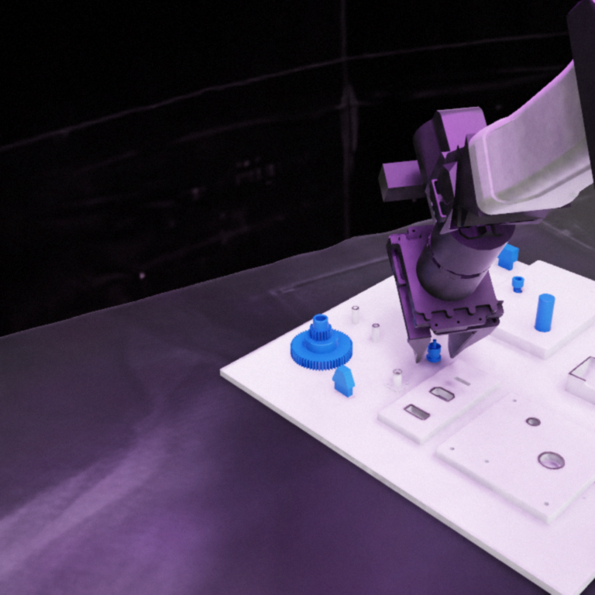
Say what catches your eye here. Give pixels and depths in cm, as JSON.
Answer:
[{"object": "large blue round gear", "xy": [300, 351], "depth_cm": 82.5}, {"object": "blue peg", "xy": [544, 306], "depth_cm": 82.2}, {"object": "small blue gear", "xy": [321, 333], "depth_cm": 81.4}]

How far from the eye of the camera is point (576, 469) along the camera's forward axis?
2.213ft

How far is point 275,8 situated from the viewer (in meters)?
1.37

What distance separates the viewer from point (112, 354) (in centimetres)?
86.0

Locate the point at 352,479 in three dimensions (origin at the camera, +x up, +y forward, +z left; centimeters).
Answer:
(-15.0, 69.4, -4.5)

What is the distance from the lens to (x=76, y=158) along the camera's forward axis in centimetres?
123.6

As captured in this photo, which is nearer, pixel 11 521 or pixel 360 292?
pixel 11 521

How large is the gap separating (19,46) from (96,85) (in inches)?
4.89

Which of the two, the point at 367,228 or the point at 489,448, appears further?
the point at 367,228

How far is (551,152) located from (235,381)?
42.8 centimetres

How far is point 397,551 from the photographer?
0.63 metres

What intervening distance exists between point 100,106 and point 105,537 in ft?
2.51

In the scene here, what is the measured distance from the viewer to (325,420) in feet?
2.46

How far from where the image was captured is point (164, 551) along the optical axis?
24.95 inches

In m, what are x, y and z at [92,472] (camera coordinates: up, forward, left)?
(-0.149, 0.710, 0.173)

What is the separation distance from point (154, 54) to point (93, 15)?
0.11m

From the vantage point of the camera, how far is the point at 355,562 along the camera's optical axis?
0.62 metres

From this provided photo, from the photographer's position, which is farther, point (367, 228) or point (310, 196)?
point (367, 228)
